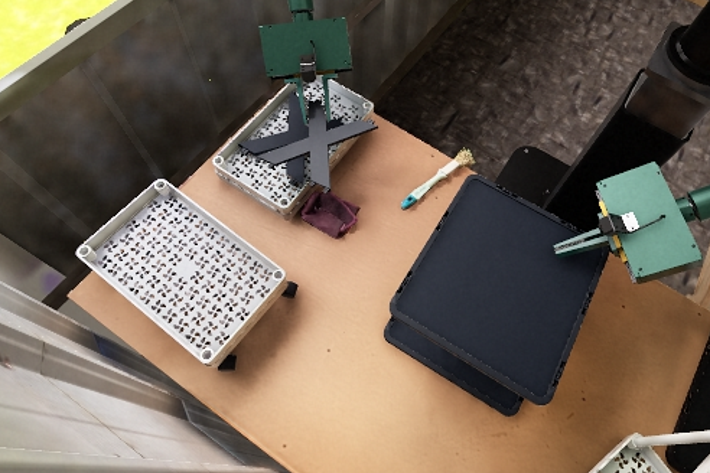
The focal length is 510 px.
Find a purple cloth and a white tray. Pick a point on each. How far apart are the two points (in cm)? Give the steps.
Purple cloth: at (331, 215), depth ~ 95.0 cm
White tray: at (241, 180), depth ~ 91.8 cm
Difference in the image plane ~ 16.9 cm
Depth difference = 95.0 - 91.8 = 3.2 cm
Distance = sqrt(difference in the image plane**2 + depth difference**2) = sqrt(16.9**2 + 3.2**2) = 17.2 cm
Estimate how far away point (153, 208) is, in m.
0.899
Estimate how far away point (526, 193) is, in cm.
157.4
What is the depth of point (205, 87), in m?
1.191
